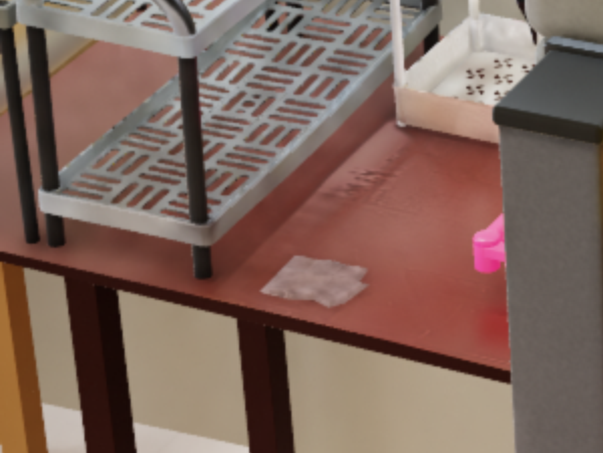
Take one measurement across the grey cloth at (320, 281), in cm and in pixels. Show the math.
Actual size ~ 9.9 cm
Edges: (277, 273), (361, 290)
Size in the image = sqrt((361 - 277)**2 + (290 - 273)**2) = 86 px
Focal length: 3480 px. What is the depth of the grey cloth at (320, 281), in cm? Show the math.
Depth = focal length * actual size / size in the image = 3480 * 9.9 / 86 = 400.6 cm
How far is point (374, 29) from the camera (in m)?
4.197
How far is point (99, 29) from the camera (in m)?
3.704
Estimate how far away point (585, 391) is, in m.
3.250
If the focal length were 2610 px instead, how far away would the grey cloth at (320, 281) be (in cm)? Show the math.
Depth = focal length * actual size / size in the image = 2610 * 9.9 / 86 = 300.5 cm
